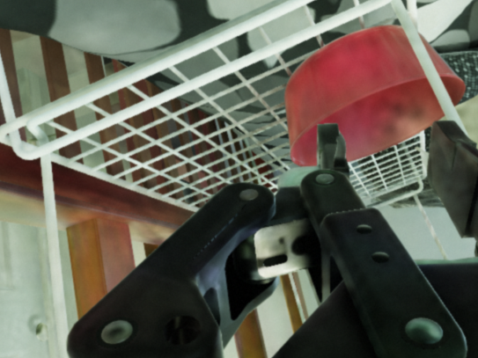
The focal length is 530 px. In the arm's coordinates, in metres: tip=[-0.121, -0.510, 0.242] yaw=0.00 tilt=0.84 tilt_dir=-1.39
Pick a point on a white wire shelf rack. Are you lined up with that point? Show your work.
White wire shelf rack: at (170, 94)
Where the gripper would land if it went straight down: above the picture
Offset right in the picture ≈ -0.079 m
Offset up in the picture ≈ -0.092 m
Picture right, in the arm's axes = (cos(yaw), sin(yaw)) = (cos(0.00), sin(0.00)) = (1.000, 0.000)
Picture up, in the arm's axes = (-sin(yaw), cos(yaw)) = (0.000, 1.000)
Move = offset right × picture right + offset up × picture up = -0.079 × (1.000, 0.000) + (-0.092) × (0.000, 1.000) = (-0.079, -0.092) m
Target = tip + move = (-0.121, -0.510) + (-0.079, -0.092) = (-0.200, -0.602) m
Distance to move = √((-0.079)² + (-0.092)²) = 0.121 m
Lined up (within 0.02 m)? 0.121 ≥ 0.02, so no
